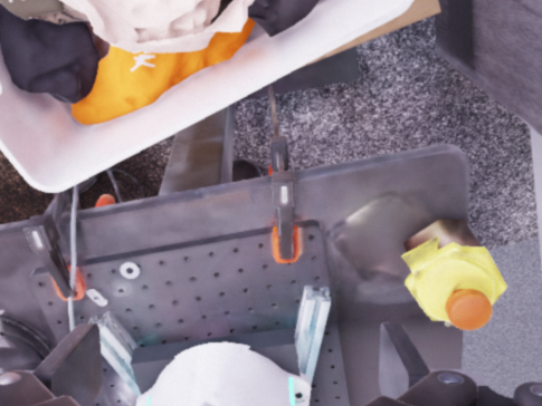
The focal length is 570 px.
### Which of the two, the spot at 157,20 or the spot at 276,325, is further from the camera? Answer in a sentence.
The spot at 276,325 is deeper.

### Check whether the distance from the camera to the clamp at 279,162 exceeds 99 cm.
no

### Give me the direct distance from the black clothing at 56,71 to the spot at 178,386. Answer in centimetres. Tell me briefly.
About 33.4 cm, straight-line.

### Which is the more distant of the spot at 88,199 and the black clothing at 56,71? Tell me briefly.
Farther: the spot at 88,199

### Is the spot at 132,193 nearer the camera than the spot at 178,386 is?
no

